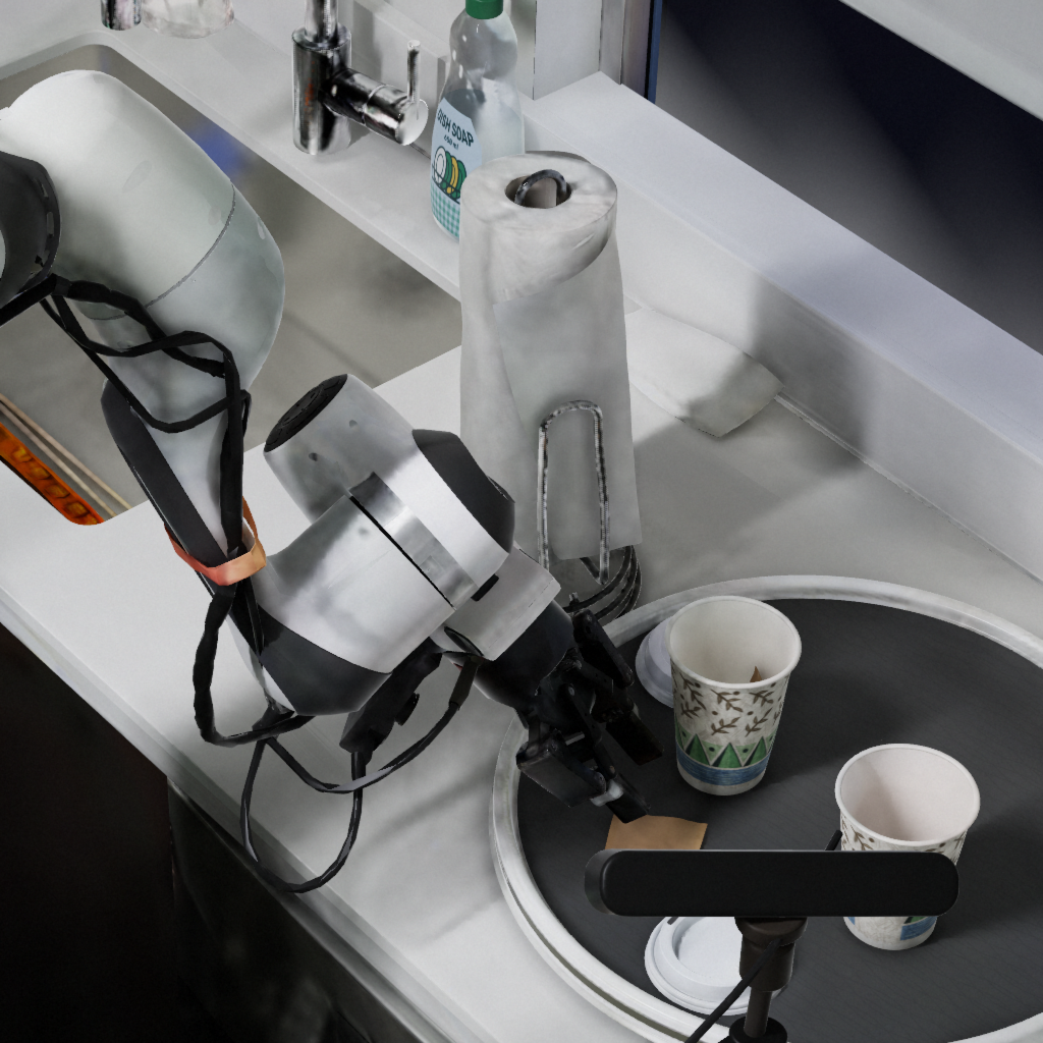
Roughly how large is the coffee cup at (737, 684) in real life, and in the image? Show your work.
True size: about 13.2 cm
Endpoints: (728, 596), (748, 790)
Size in pixels = sqrt((748 - 728)^2 + (790 - 596)^2) = 195 px
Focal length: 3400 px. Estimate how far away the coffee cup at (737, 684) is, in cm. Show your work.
Distance from the camera = focal length * true size / size in pixels = 3400 * 13.2 / 195 = 230.2 cm
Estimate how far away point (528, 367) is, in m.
2.262
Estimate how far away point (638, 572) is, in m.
2.460
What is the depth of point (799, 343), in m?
2.578
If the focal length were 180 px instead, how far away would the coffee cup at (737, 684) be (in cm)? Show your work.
Distance from the camera = focal length * true size / size in pixels = 180 * 13.2 / 195 = 12.2 cm
